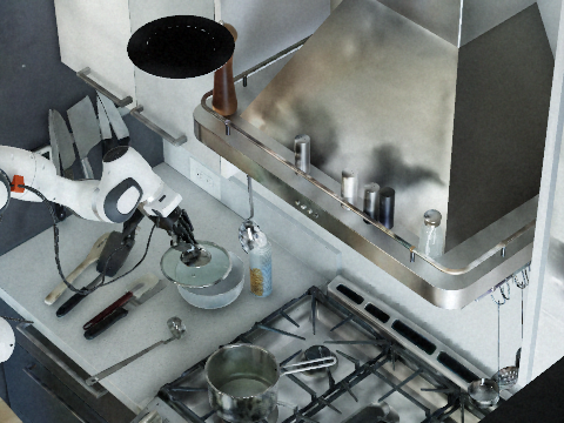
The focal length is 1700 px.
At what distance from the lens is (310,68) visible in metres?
3.429

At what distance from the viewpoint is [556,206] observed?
3.056 metres

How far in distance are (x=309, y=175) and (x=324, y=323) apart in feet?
3.190

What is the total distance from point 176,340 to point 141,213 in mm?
342

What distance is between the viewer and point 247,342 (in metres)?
4.117

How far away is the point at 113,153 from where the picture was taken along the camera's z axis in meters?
3.974

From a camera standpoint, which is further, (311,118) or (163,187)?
(163,187)

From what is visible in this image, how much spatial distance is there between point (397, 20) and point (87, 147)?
1.368m

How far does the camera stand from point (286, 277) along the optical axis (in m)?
4.349

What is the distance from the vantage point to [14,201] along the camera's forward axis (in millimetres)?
4361

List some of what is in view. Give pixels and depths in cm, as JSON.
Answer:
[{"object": "glass pot lid", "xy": [181, 270], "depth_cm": 414.8}, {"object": "steel saucepan", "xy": [250, 381], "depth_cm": 401.9}, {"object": "dark red handled utensil", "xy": [139, 283], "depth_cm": 432.6}]

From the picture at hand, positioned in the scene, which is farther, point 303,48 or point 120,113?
point 120,113

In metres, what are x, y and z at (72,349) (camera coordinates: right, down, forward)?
(-0.515, 0.339, 4.165)

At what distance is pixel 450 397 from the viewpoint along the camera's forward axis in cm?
400.1

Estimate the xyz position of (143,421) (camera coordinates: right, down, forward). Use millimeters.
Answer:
(-320, 486, 3934)

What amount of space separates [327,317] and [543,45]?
45.84 inches

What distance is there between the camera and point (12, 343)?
144.30 inches

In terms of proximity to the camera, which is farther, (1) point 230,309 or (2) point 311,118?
(1) point 230,309
